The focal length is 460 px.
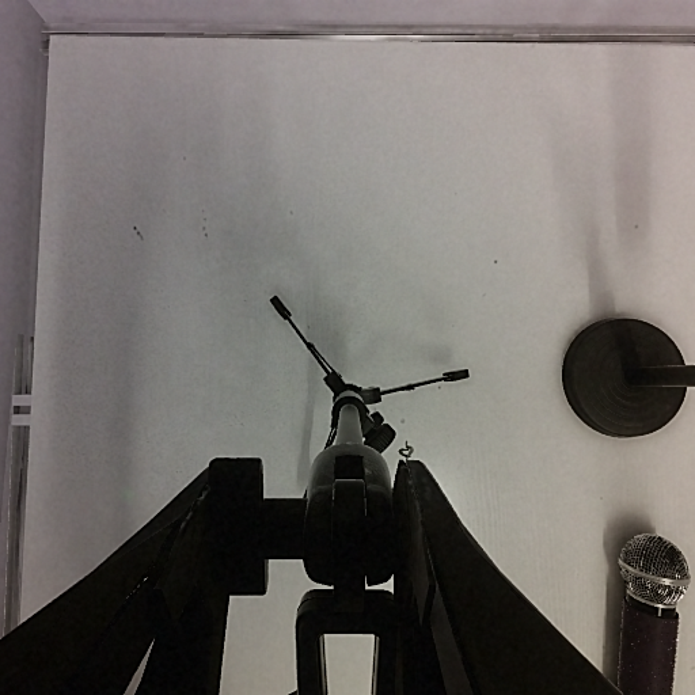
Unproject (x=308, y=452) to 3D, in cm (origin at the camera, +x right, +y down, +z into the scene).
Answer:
(-3.5, 9.6, 42.1)

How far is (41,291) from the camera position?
42.7cm

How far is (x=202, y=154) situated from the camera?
0.44 metres

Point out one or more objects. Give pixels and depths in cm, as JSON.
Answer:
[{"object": "black tripod microphone stand", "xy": [352, 534], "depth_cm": 7.7}, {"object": "purple glitter microphone", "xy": [652, 603], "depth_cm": 37.8}]

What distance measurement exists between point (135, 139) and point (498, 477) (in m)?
0.47

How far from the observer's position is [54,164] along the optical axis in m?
0.44

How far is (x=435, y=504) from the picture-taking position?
72mm

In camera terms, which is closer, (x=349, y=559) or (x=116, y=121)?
(x=349, y=559)

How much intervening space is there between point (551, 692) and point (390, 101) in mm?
490

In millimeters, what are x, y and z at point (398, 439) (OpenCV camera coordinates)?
(47, 85, 424)

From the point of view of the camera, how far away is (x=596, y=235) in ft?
1.45

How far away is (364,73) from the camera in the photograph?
449mm

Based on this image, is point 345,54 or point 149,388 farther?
point 345,54

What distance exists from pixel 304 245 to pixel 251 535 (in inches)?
14.90

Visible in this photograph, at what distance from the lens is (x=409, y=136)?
1.461 ft

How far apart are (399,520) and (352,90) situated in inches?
18.14

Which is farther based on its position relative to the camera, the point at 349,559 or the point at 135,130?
the point at 135,130

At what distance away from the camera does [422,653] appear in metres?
0.07
